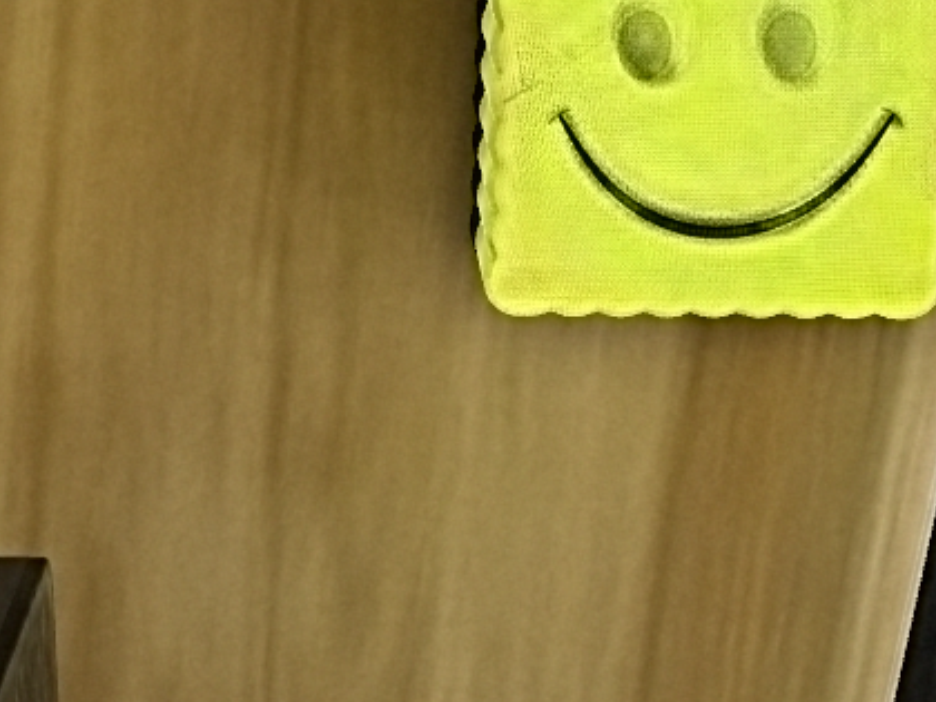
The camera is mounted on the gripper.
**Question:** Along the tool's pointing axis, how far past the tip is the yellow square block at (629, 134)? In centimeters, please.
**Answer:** 5.9 cm

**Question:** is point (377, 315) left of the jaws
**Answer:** yes

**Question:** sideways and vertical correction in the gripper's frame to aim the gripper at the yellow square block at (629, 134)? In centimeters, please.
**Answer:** right 1.6 cm / up 2.5 cm

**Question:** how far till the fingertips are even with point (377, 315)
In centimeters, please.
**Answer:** 7.9 cm

